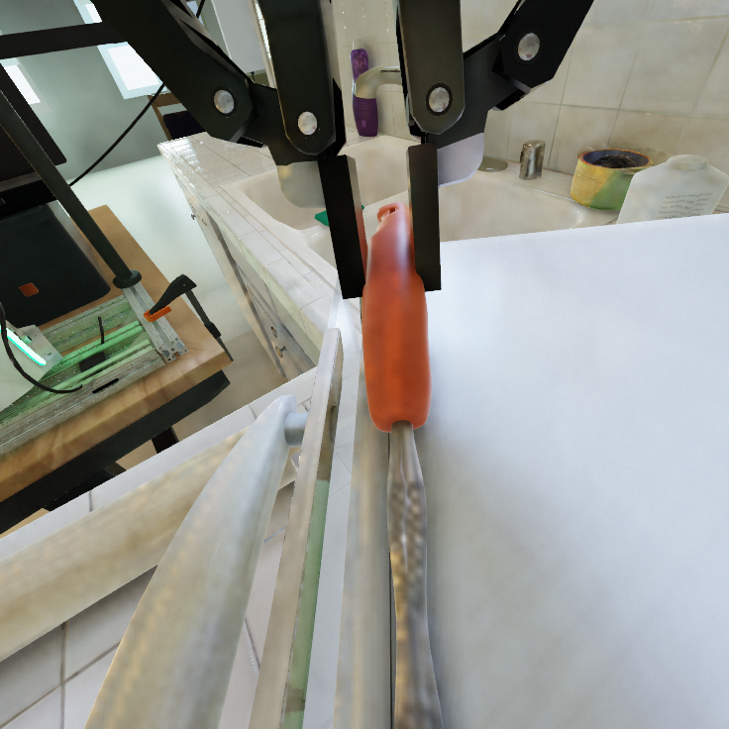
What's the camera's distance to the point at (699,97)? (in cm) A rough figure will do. 46
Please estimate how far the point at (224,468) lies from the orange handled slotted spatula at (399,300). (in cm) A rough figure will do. 7
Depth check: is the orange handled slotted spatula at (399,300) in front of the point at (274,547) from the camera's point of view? Yes.
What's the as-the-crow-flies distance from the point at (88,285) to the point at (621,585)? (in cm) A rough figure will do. 97
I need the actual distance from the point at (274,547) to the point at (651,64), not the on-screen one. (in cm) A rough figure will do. 82
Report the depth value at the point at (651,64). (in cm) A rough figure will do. 48
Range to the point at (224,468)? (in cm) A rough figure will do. 10
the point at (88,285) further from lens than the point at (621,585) Yes.
